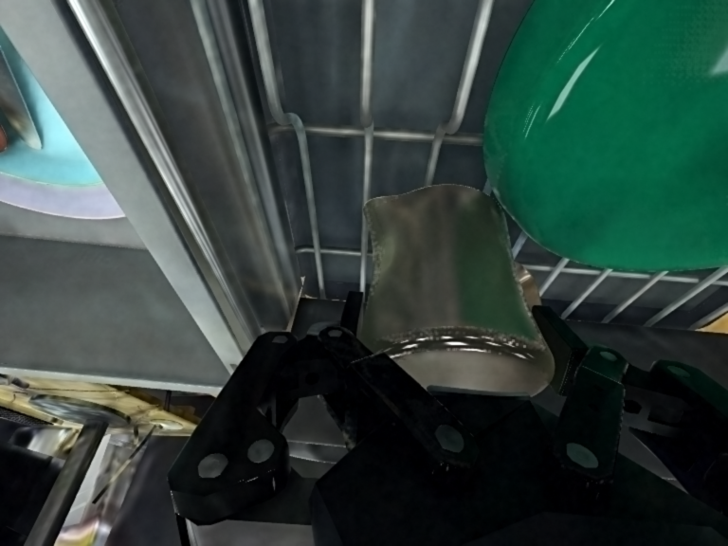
Need depth of the spot at pixel x=609, y=337 from the camera.
A) 13.5 in
B) 8.9 in
Answer: B)
Of the two, the knife located at x=20, y=112 and the spot at pixel x=593, y=175, which one is farther back?
A) the knife located at x=20, y=112
B) the spot at pixel x=593, y=175
Answer: A)
Does the spot at pixel x=259, y=430 lie farther from the camera than the spot at pixel x=486, y=75?
A) Yes
B) No
Answer: B)
